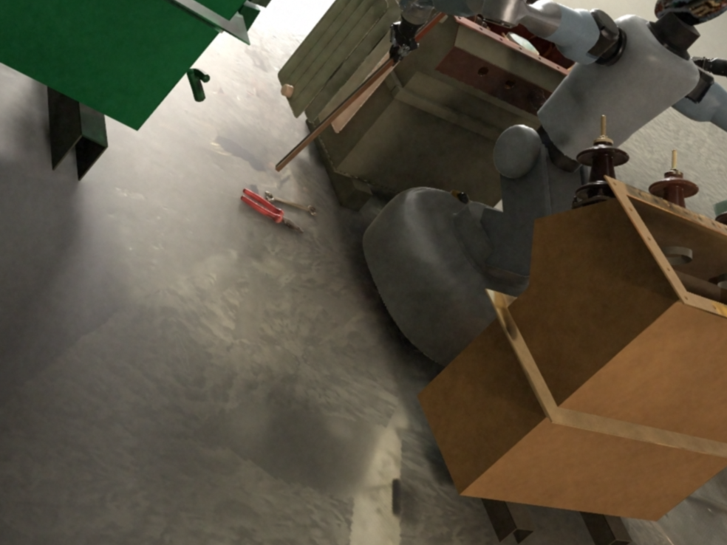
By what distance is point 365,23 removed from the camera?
337.8 centimetres

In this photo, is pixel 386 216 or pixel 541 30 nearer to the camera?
pixel 541 30

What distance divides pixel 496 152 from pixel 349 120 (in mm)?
517

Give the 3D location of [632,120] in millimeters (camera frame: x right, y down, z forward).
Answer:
(686, -390, 3188)

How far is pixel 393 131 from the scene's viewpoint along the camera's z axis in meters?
3.600

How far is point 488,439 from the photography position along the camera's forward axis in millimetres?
2913

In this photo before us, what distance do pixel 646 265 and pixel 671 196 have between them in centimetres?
54.3

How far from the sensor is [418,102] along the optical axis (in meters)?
3.514

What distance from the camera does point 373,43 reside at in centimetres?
342.5

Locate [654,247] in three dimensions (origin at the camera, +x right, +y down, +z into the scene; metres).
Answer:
(0.616, -0.054, 2.645)

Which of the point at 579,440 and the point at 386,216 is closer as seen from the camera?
the point at 579,440

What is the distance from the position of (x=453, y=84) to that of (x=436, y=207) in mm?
364

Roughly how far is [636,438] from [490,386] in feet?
1.175

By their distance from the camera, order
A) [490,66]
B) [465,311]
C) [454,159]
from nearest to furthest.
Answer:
[465,311], [490,66], [454,159]

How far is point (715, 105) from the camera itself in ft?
10.781

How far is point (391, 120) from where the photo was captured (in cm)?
356.4

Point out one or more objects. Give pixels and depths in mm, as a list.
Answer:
- brown rod (360, 88): 3383 mm
- brown transformer box (612, 358): 2694 mm
- red handled pliers (278, 219): 3374 mm

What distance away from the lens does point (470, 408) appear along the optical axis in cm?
297.5
